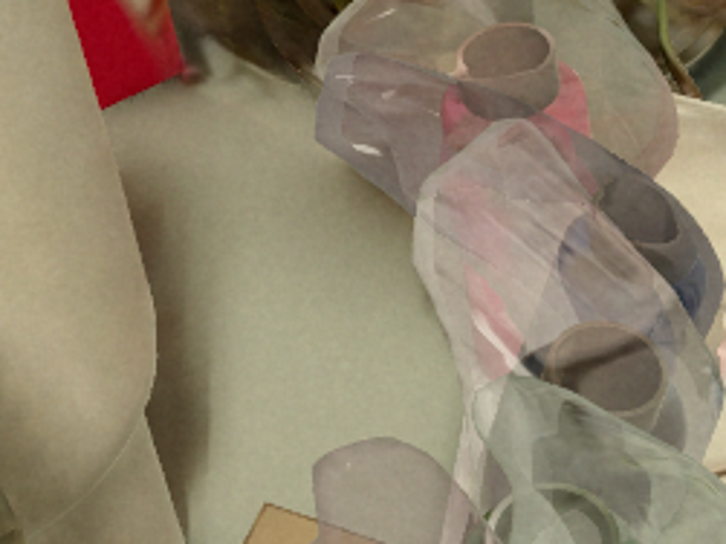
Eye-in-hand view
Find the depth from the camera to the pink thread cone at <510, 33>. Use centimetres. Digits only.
30.2
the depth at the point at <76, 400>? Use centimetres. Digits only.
24.4
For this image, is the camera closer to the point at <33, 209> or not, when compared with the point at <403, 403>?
Yes
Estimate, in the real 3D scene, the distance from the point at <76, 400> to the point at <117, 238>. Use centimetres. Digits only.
3.5
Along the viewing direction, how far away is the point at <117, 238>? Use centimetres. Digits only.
24.7
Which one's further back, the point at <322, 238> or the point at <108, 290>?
point at <322, 238>
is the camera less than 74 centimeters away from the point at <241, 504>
Yes
